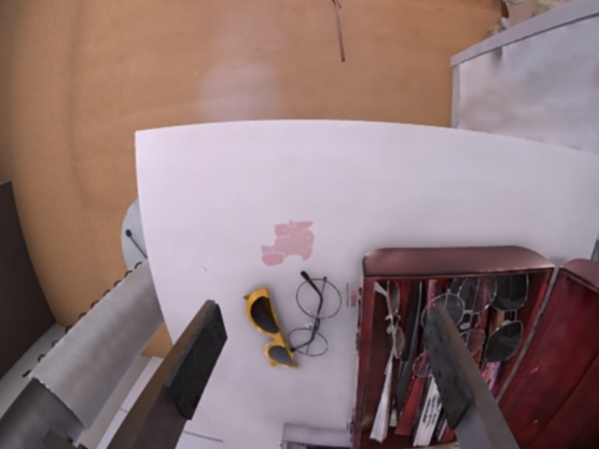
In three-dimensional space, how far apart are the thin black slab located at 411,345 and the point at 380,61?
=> 893 millimeters
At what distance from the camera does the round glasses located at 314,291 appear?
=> 319 millimeters
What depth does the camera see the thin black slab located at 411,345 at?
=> 310 millimeters
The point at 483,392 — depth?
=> 65 millimeters
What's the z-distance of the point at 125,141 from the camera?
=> 1075 millimeters
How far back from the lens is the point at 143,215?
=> 331 millimeters
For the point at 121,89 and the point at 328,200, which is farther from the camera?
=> the point at 121,89
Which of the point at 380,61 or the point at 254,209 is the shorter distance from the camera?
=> the point at 254,209
